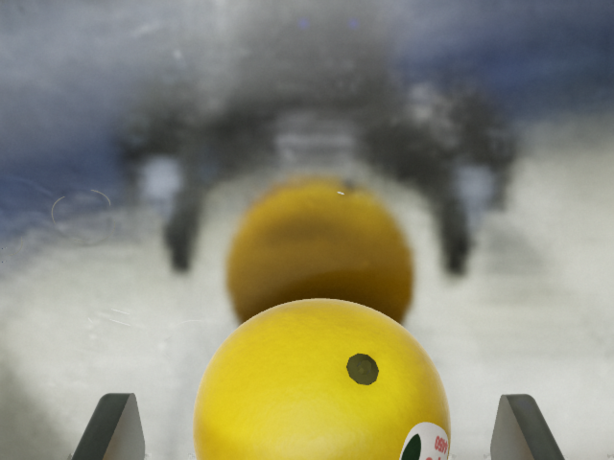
Query: Could you estimate how far the spot at pixel <113, 95> is from the camera? Write numbers in words.
Result: Five inches
Query: Camera-to-spot at pixel <199, 425> range? Write numbers in words.
Result: Five inches
Query: From this vantage point, how far off is the spot at pixel <540, 422>? Write numbers in words.
Result: Five inches
Query: How much distance separates the camera from the spot at pixel <462, 55>? Write numbers in words.
Result: Five inches
Query: Is the spot at pixel <39, 278> located more distant from the camera compared to the spot at pixel <4, 131>?
Result: Yes
Query: For this image, determine the depth of the spot at pixel <96, 366>. Write numbers in words.
Result: Seven inches
Query: Please estimate how far the spot at pixel <4, 131> lies from the spot at pixel <113, 95>. Write numbers in words.
Result: One inch
